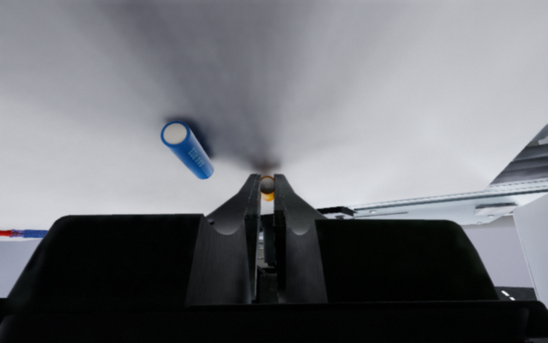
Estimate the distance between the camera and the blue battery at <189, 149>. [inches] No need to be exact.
About 4 inches.
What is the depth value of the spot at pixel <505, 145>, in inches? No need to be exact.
I'd say 5 inches.
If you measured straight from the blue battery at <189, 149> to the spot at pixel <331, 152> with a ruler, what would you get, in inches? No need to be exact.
I'd say 3 inches.
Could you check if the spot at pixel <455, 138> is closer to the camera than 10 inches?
yep
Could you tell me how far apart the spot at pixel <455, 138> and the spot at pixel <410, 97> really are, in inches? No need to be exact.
My estimate is 2 inches.
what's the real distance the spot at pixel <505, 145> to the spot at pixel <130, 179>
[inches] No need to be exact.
That's roughly 8 inches.
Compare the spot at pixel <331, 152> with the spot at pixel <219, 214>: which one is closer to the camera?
The spot at pixel <219, 214> is nearer.
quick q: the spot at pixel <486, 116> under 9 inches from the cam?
yep
